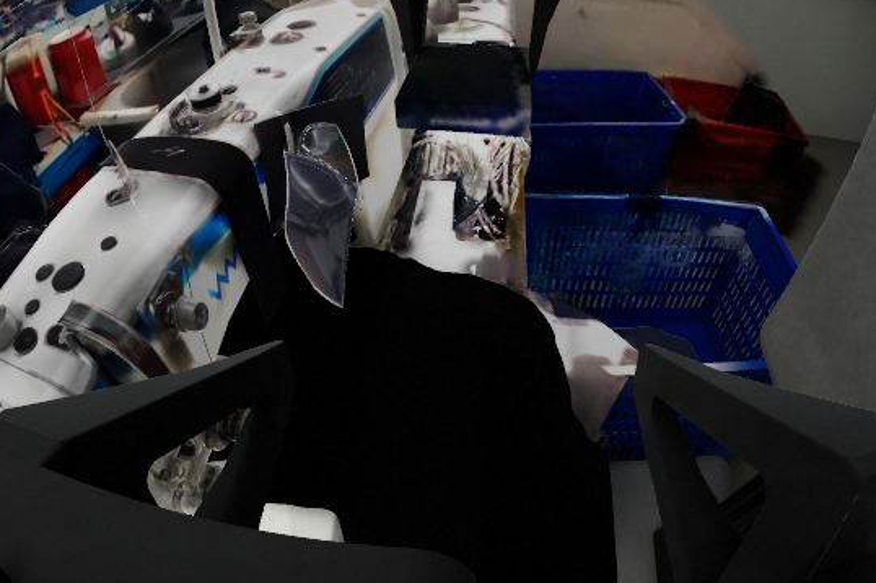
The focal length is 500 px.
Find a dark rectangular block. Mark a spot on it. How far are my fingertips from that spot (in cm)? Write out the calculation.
Where the fingertips would meet: pixel (461, 369), depth ~ 11.9 cm
Dark rectangular block: pixel (433, 96), depth ~ 20.7 cm
Ahead = object depth - fingertip depth = 20.7 - 11.9 = 8.8 cm
Right of the fingertips ~ -1.5 cm
Down from the fingertips ~ -9.0 cm
Distance = sqrt(ahead**2 + right**2 + down**2) = sqrt(8.8**2 + (-1.5)**2 + (-9.0)**2) = 12.7 cm
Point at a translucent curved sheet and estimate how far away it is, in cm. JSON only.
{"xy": [324, 251], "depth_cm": 27.3}
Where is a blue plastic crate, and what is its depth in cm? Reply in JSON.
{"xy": [720, 217], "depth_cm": 108.4}
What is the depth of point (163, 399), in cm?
6.5
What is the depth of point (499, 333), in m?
0.368
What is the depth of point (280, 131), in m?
0.277
